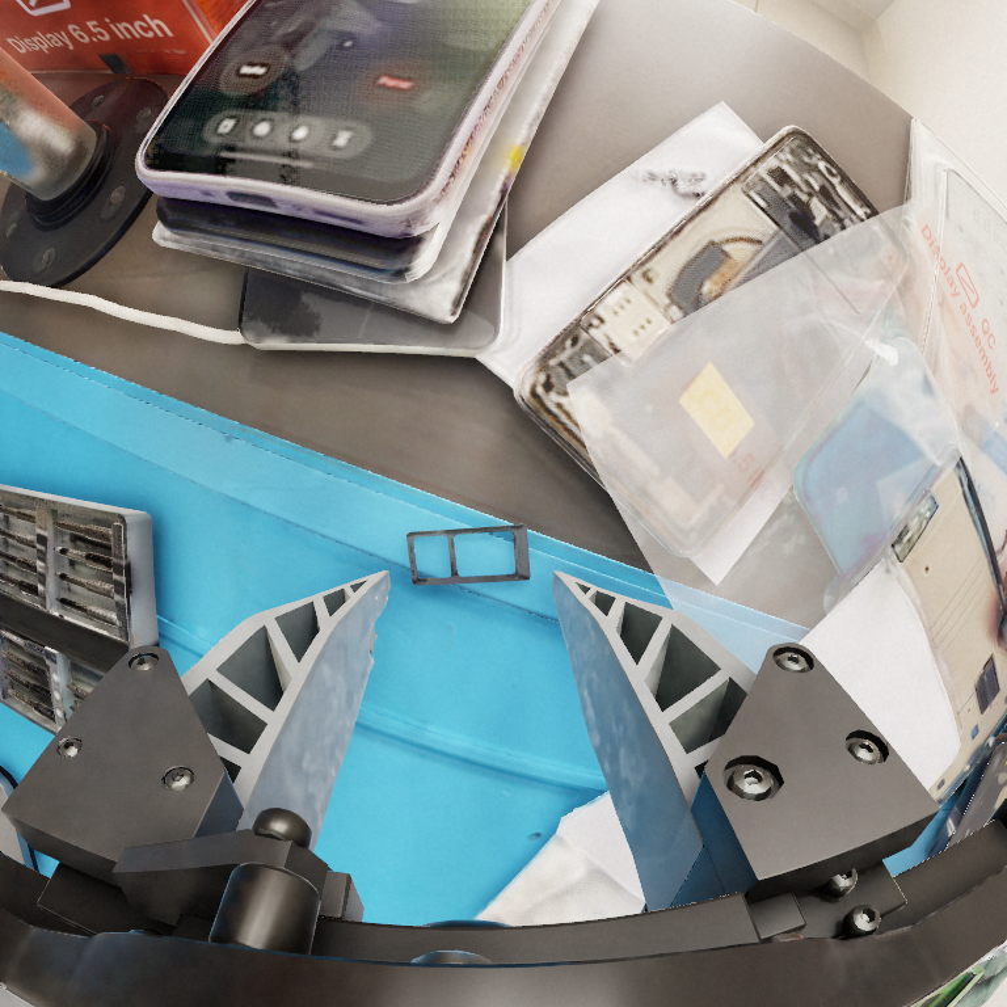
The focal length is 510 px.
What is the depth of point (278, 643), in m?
0.07
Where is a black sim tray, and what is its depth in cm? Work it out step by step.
Location: (519, 548)
Endpoints: (409, 560), (528, 551)
Apparent size = sqrt((528 - 409)^2 + (560 - 551)^2) = 119 px
Physical size: about 3.0 cm
Depth = focal length * physical size / apparent size = 510 * 3.0 / 119 = 12.9 cm
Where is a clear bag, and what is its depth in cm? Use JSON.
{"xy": [758, 438], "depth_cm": 12.2}
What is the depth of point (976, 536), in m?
0.13
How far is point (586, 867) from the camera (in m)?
0.13
